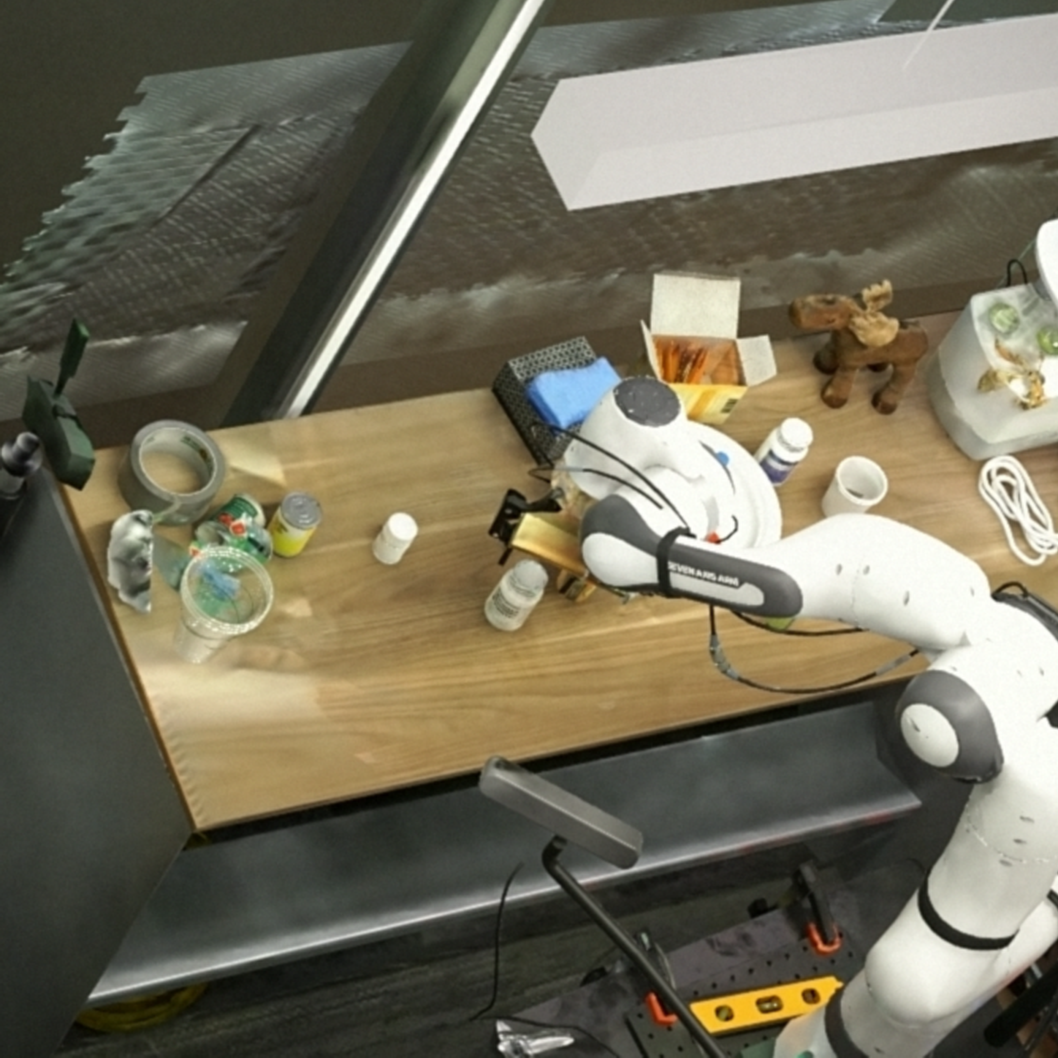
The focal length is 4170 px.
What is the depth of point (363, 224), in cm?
433.0
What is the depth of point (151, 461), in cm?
449.0
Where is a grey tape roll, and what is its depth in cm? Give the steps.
Position in the image: (135, 480)
Opposite edges: (128, 448), (213, 497)
Apparent span = √((213 − 128)² + (497 − 448)²) = 98 px
True span ≈ 10.4 cm
Distance = focal length × true span ÷ apparent span = 4170 × 10.4 ÷ 98 = 442.5 cm
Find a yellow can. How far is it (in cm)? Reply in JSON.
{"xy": [287, 544], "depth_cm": 446.5}
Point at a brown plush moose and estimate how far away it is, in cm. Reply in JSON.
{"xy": [887, 346], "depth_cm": 482.5}
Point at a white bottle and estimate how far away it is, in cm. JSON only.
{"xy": [498, 608], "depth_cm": 452.1}
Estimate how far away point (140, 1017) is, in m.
5.309
